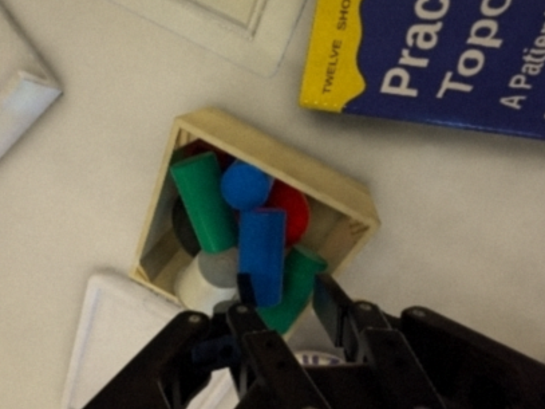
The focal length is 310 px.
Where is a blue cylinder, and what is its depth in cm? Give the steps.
Location: (265, 232)
Endpoints: (238, 256), (283, 258)
Size in pixels = sqrt((283 - 238)^2 + (258 - 256)^2) = 45 px
Physical size: about 2.8 cm
Distance = focal length * physical size / size in pixels = 310 * 2.8 / 45 = 19.3 cm
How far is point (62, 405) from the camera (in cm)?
49.1
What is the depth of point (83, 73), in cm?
24.3
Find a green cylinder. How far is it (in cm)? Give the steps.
Location: (197, 196)
Endpoints: (191, 156), (222, 250)
Size in pixels = sqrt((222 - 191)^2 + (250 - 156)^2) = 99 px
Physical size: about 6.1 cm
Distance = focal length * physical size / size in pixels = 310 * 6.1 / 99 = 19.1 cm
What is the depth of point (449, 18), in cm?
14.2
